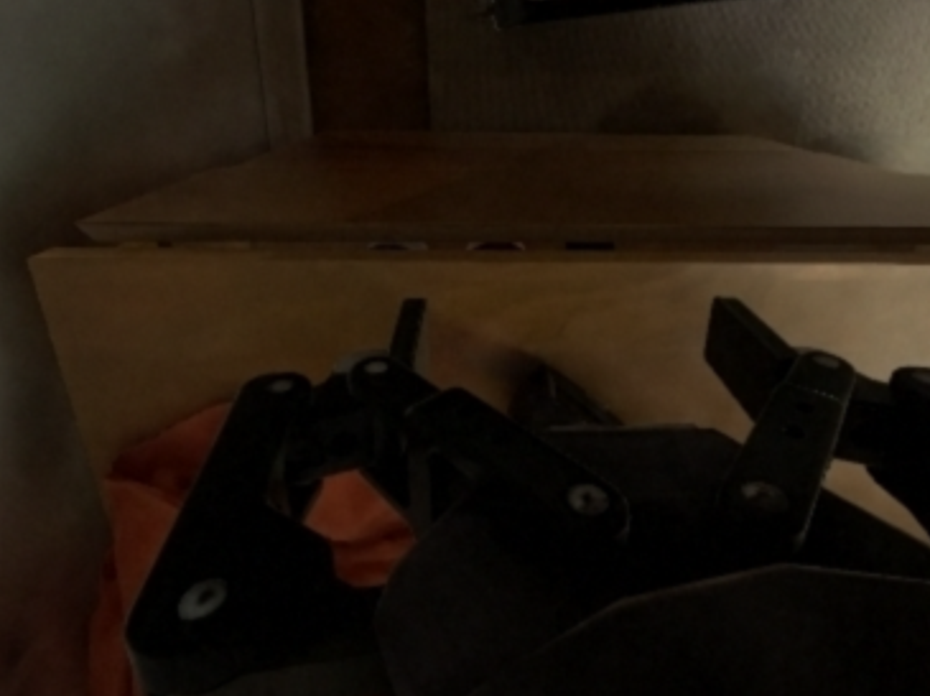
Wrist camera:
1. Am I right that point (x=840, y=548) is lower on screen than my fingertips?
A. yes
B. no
A.
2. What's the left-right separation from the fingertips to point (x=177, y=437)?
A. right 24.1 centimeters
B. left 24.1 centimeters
B.
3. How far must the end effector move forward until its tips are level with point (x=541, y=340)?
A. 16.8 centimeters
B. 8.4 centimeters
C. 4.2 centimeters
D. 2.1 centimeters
A.
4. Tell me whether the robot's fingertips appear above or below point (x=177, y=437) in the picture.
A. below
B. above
B.
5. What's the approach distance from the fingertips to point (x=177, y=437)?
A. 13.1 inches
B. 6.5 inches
B.
